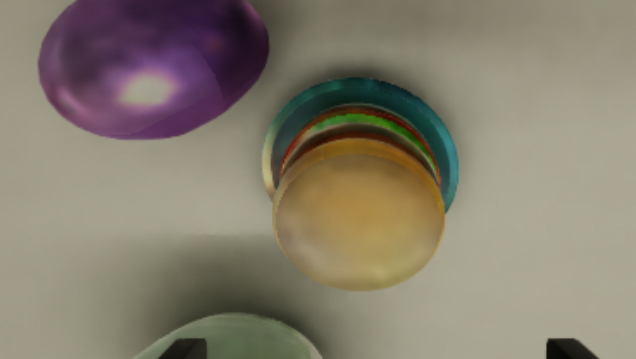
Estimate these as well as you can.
- Is the purple toy vegetable at (x=190, y=26) less than 0.08 metres away from where the picture was taken? Write 1 for yes and 0 for no.
- 0
- What is the distance between the camera and the spot at pixel (x=602, y=230)?
- 0.175 metres
- Please tell me the depth of the spot at pixel (x=469, y=301) as seen from the camera.
- 0.208 metres
- In terms of distance to the camera, which is greater: the spot at pixel (x=56, y=104) or the spot at pixel (x=278, y=154)?
- the spot at pixel (x=278, y=154)
- How far away does the spot at pixel (x=243, y=73) sit from the point where this was shot?
- 0.133 metres
